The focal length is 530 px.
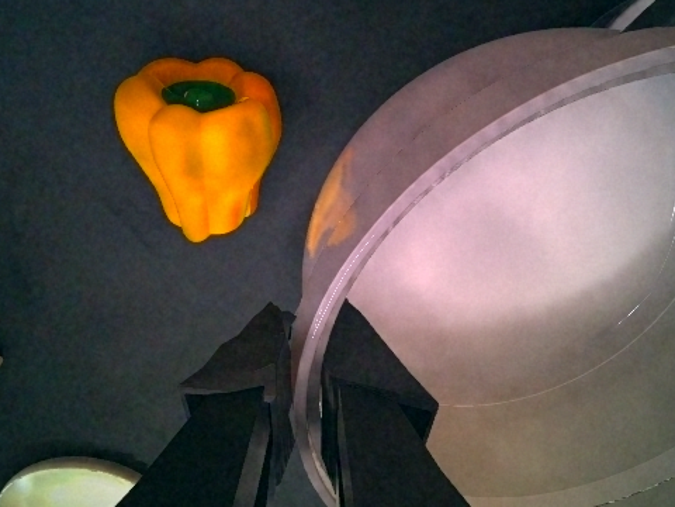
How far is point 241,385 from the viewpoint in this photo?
0.08 m

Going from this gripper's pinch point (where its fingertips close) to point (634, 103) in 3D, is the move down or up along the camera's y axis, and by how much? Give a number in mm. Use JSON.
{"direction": "up", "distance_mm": 48}

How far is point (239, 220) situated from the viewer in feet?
0.63

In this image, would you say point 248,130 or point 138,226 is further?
point 138,226

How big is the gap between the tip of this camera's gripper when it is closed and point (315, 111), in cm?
11.2

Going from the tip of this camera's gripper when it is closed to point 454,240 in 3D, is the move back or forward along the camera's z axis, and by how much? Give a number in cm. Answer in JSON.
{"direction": "forward", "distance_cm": 3.0}

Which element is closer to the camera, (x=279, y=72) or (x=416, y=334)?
(x=416, y=334)

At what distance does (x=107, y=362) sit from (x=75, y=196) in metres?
0.09

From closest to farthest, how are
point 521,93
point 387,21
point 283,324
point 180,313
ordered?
point 521,93, point 283,324, point 387,21, point 180,313

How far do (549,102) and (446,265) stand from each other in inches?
3.12

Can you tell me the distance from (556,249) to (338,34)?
0.342ft

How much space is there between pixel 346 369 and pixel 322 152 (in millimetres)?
138

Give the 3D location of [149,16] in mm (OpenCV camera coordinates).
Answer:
(-65, -82, 180)

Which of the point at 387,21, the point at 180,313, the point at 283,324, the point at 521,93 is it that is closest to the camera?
the point at 521,93

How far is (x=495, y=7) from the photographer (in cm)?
18.1

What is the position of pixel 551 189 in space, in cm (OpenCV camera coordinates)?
(5.4, -1.6, 13.3)

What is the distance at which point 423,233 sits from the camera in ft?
0.44

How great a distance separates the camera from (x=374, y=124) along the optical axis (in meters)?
0.10

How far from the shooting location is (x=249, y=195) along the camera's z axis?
0.19 metres

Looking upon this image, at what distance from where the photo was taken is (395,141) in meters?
0.09

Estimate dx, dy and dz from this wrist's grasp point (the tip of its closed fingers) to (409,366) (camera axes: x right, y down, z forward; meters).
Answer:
(0.027, 0.020, 0.050)

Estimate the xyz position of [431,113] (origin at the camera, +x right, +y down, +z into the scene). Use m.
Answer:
(0.016, -0.023, 0.088)

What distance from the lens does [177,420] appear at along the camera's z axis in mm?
277

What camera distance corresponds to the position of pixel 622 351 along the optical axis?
0.15m

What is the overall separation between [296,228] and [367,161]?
0.13 meters

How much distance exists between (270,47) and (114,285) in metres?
0.13

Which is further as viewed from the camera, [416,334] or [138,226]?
[138,226]
